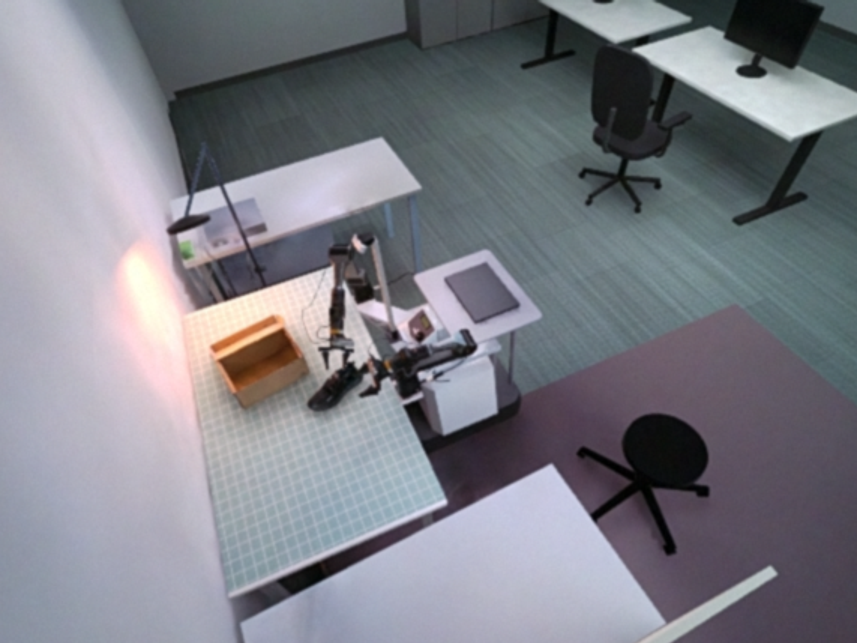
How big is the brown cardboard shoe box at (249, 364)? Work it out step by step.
Physical size ≈ 34.8 cm
Opposite edges: (225, 378), (293, 341)
Apparent size = √((293 - 225)² + (378 - 341)²) = 77 px
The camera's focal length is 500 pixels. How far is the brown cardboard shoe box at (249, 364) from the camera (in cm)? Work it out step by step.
Distance = focal length · physical size / apparent size = 500 · 34.8 / 77 = 226.0 cm
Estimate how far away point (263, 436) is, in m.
2.047
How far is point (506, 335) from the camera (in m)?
3.233
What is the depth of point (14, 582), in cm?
79.1
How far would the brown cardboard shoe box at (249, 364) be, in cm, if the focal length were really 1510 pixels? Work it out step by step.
Distance = focal length · physical size / apparent size = 1510 · 34.8 / 77 = 682.4 cm
